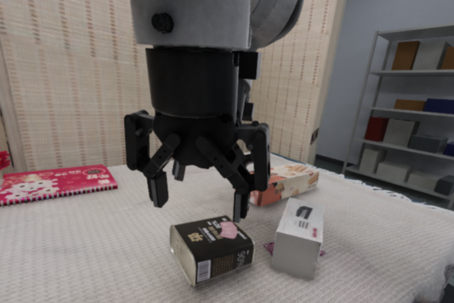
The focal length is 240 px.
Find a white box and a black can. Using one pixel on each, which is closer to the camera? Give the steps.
White box: at (303, 225), depth ≈ 35.4 cm
Black can: at (212, 241), depth ≈ 32.0 cm
Comparison: 32.0 < 35.4
Closer: black can
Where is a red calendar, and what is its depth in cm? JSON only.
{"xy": [57, 184], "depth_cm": 53.6}
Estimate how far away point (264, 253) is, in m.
0.38
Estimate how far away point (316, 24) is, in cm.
89.0
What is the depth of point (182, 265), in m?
0.33
